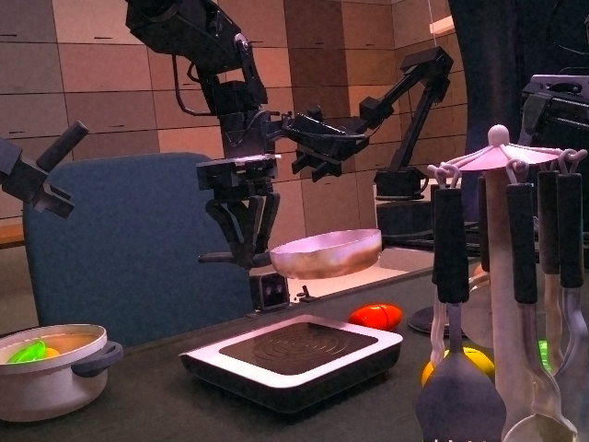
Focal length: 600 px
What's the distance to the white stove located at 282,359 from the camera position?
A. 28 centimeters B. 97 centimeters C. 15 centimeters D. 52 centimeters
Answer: D
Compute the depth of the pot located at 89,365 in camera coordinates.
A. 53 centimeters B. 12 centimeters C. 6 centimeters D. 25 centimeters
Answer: A
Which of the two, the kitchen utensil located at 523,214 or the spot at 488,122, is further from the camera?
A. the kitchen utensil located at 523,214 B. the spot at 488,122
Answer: B
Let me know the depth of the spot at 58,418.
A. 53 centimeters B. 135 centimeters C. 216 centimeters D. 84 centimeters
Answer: A
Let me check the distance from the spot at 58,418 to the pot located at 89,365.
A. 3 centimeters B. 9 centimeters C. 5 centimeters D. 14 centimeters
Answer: C
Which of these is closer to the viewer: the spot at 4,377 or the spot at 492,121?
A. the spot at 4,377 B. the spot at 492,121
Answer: A
